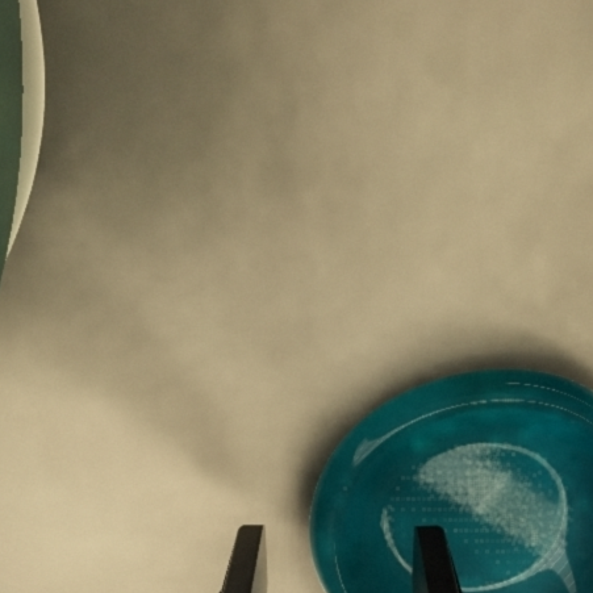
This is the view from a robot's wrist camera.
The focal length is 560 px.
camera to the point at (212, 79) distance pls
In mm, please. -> 132 mm
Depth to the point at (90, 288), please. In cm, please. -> 15 cm
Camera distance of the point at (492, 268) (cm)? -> 14 cm
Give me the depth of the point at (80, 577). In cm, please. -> 18 cm
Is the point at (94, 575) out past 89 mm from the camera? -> yes
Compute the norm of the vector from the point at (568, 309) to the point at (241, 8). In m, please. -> 0.11 m
